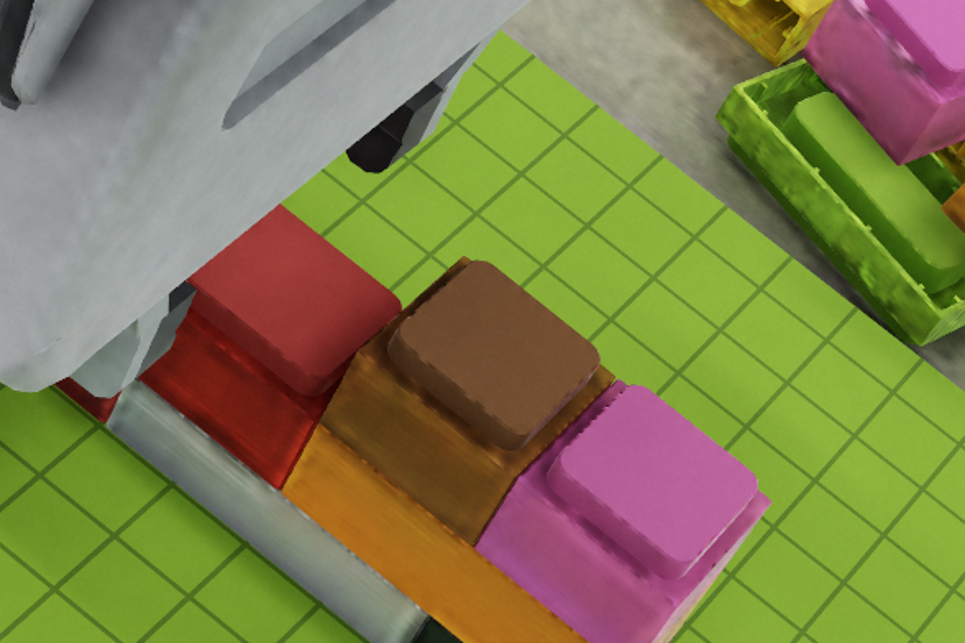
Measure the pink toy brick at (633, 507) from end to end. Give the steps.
Actual size ~ 3.7 cm
Edge pixels: (550, 610), (698, 428)
Size in pixels = sqrt((698 - 550)**2 + (610 - 428)**2) = 235 px
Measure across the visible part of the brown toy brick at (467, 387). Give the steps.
Actual size ~ 3.7 cm
Edge pixels: (390, 482), (538, 301)
Size in pixels = sqrt((538 - 390)**2 + (482 - 301)**2) = 234 px
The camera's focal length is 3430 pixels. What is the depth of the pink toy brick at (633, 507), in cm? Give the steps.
Depth = focal length * actual size / size in pixels = 3430 * 3.7 / 235 = 54.0 cm
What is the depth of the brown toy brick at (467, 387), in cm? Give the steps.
Depth = focal length * actual size / size in pixels = 3430 * 3.7 / 234 = 54.2 cm
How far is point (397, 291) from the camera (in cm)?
61.8
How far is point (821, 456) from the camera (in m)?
0.633
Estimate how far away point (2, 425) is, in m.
0.566
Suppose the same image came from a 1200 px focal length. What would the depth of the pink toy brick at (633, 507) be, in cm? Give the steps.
Depth = focal length * actual size / size in pixels = 1200 * 3.7 / 235 = 18.9 cm
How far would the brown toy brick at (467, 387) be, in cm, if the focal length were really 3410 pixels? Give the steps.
Depth = focal length * actual size / size in pixels = 3410 * 3.7 / 234 = 53.9 cm
